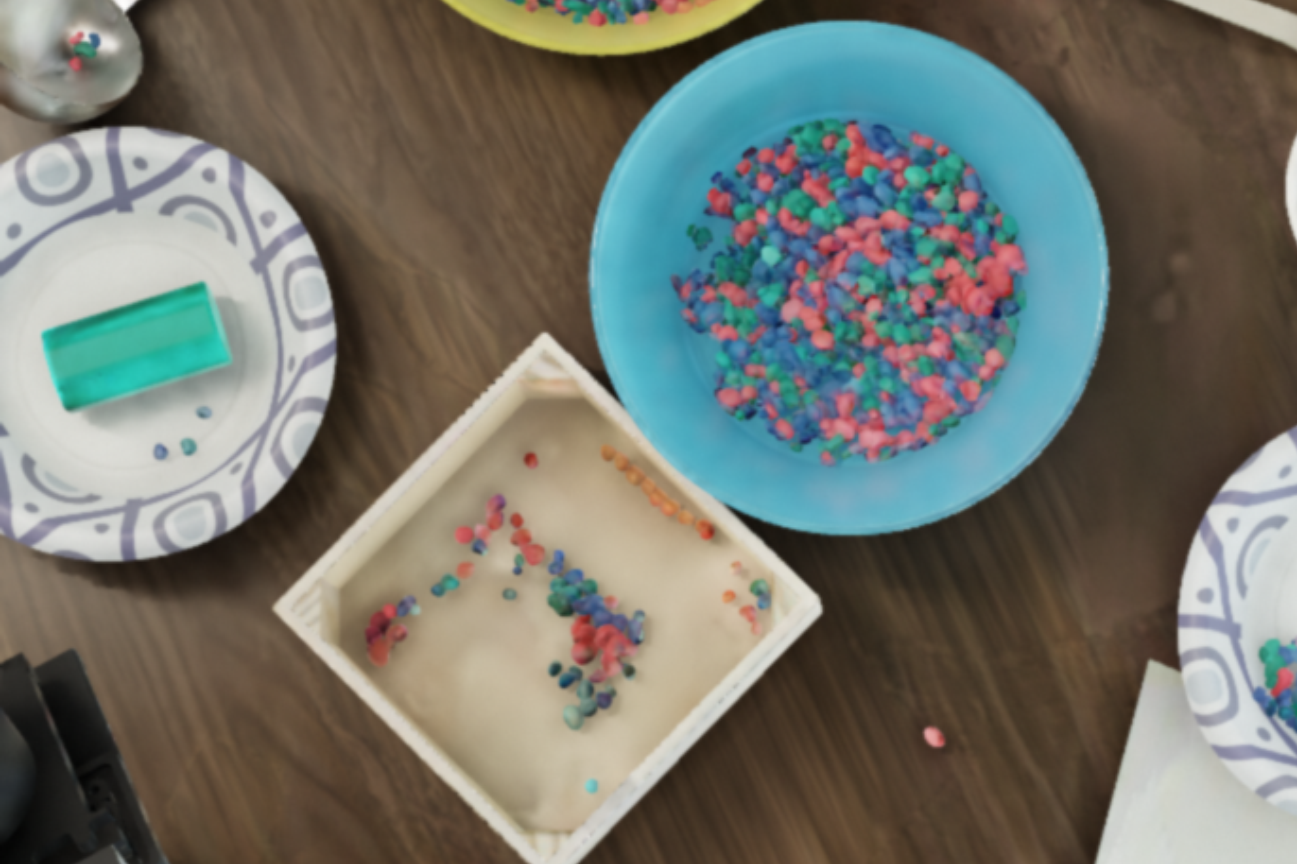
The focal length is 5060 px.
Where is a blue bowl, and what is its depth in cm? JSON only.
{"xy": [874, 82], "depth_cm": 174.7}
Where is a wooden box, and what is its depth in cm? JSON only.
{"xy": [511, 708], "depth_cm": 175.5}
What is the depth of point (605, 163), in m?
1.784
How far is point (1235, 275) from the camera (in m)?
1.772
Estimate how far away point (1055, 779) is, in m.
1.751
